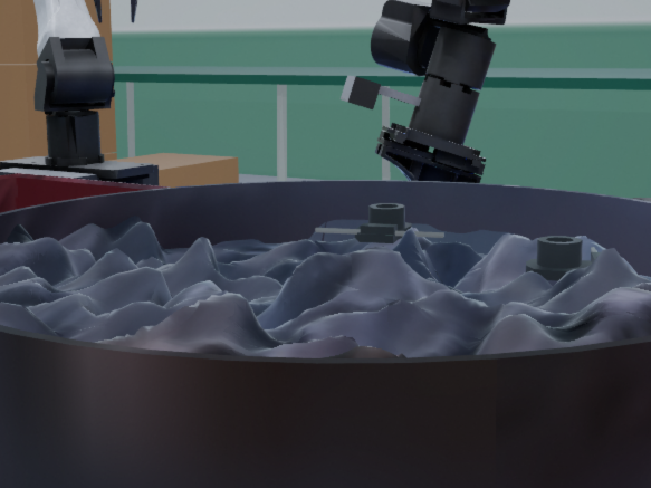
<question>Which is the far one, the spot at pixel x=395, y=132 or the spot at pixel x=357, y=456?</question>
<answer>The spot at pixel x=395, y=132</answer>
<question>Which is the far one, the spot at pixel x=89, y=411 or the spot at pixel x=274, y=210?</question>
<answer>The spot at pixel x=274, y=210</answer>
<question>Which is the far one, the spot at pixel x=67, y=158 or the spot at pixel x=204, y=468?</question>
<answer>The spot at pixel x=67, y=158</answer>
